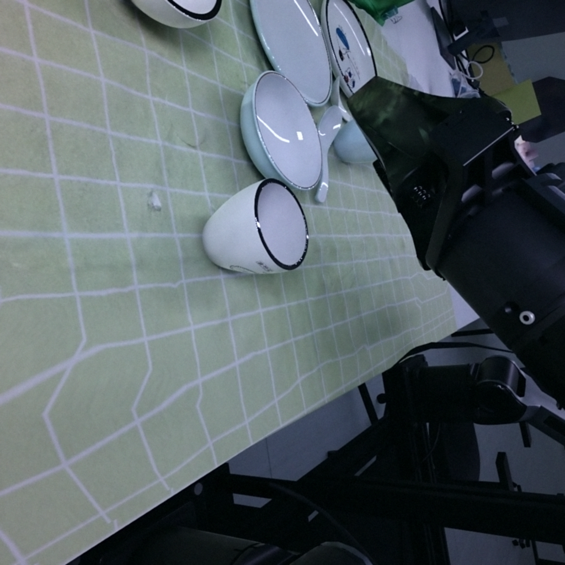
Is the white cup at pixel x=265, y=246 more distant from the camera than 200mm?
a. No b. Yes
b
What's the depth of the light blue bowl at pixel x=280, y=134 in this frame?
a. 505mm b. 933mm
a
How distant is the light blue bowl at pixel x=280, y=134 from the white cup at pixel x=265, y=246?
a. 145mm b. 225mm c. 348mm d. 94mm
b
